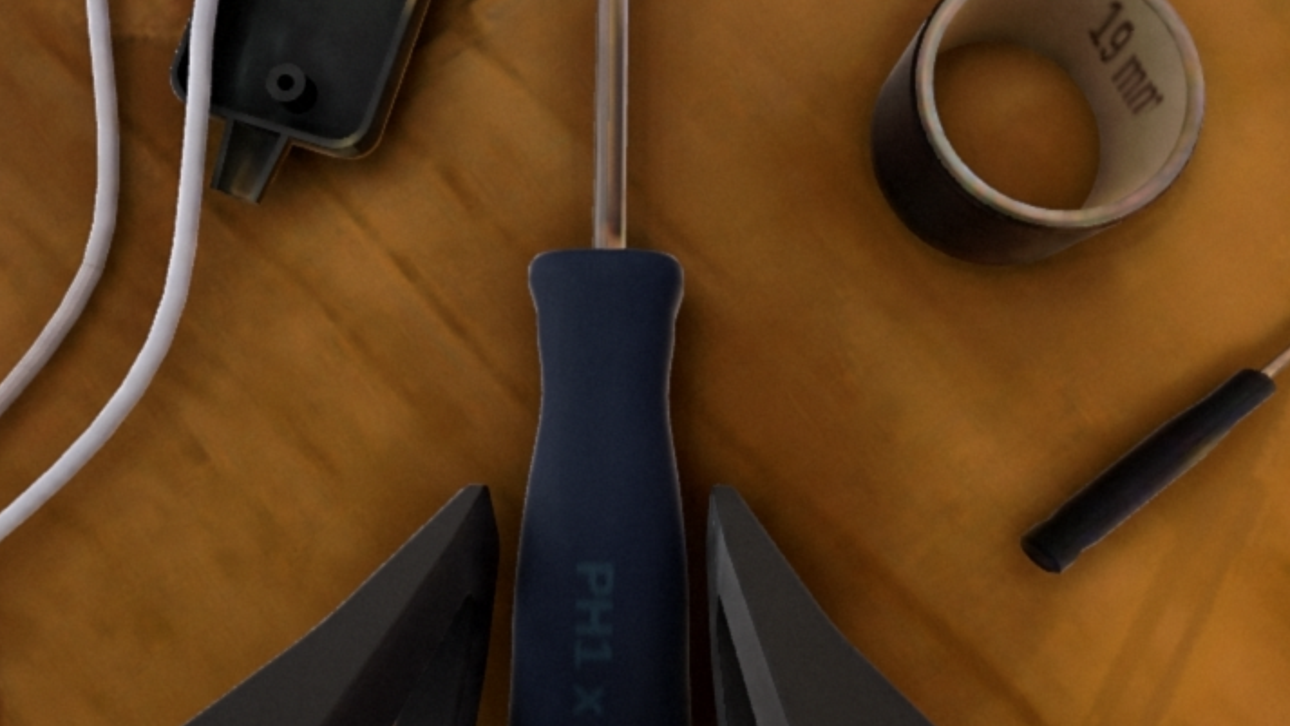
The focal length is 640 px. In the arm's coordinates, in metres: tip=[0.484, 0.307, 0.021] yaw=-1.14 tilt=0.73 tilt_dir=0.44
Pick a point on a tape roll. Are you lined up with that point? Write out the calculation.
Tape roll: pixel (1155, 67)
Where the gripper would land if lowered vertically: (605, 508)
Offset right in the picture ≈ 0.083 m
Offset up in the picture ≈ 0.068 m
Picture right, in the arm's axes = (cos(yaw), sin(yaw)) = (cos(-1.14), sin(-1.14)) = (0.418, -0.909)
Picture up, in the arm's axes = (-sin(yaw), cos(yaw)) = (0.909, 0.418)
Move = offset right * picture right + offset up * picture up = 0.083 * (0.418, -0.909) + 0.068 * (0.909, 0.418) = (0.097, -0.047) m
Target = tip + move = (0.484, 0.307) + (0.097, -0.047) = (0.581, 0.260) m
Distance to move = sqrt(0.097^2 + (-0.047)^2) = 0.108 m
Lined up (within 0.02 m)? 0.108 >= 0.02, so no
